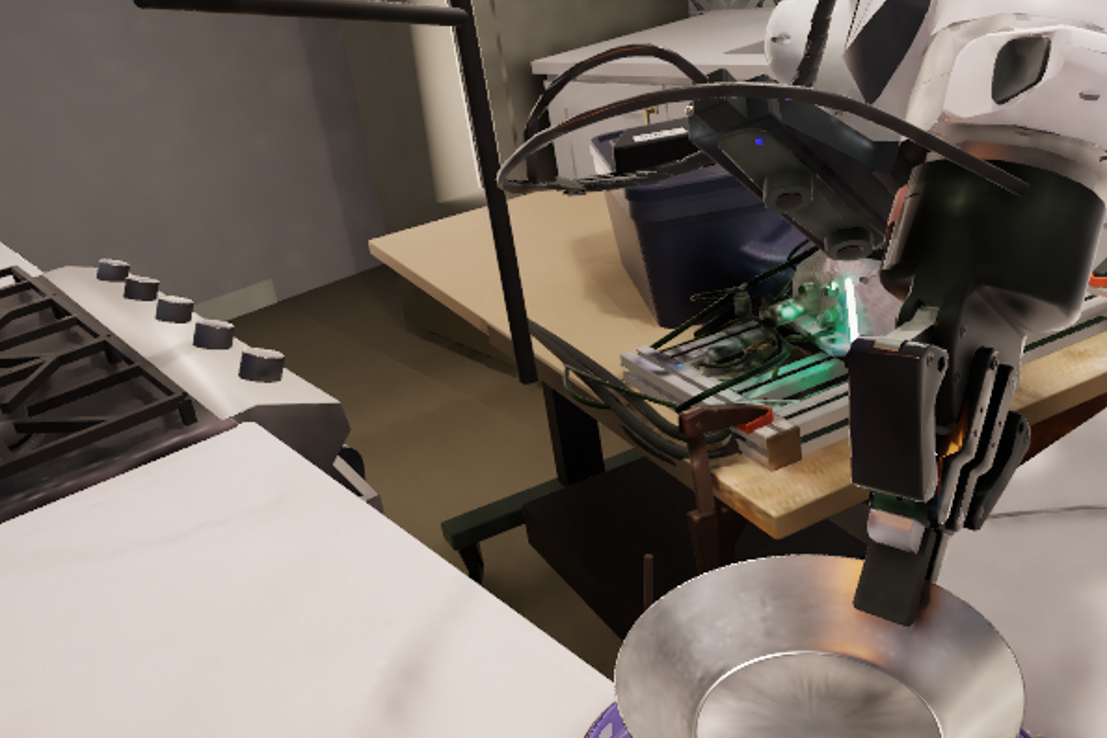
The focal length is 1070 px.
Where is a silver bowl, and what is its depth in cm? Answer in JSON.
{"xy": [711, 707], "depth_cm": 39.9}
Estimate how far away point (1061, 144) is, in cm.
39.4
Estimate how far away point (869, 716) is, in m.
0.38
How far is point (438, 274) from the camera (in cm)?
180.1
